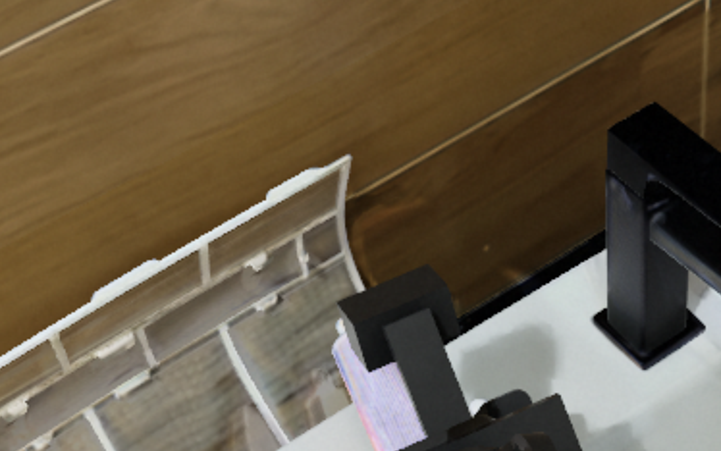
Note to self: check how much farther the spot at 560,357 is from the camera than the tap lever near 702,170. 12.0 centimetres
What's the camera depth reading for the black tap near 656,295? 71.0 centimetres
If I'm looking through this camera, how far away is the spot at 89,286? 75.1 centimetres
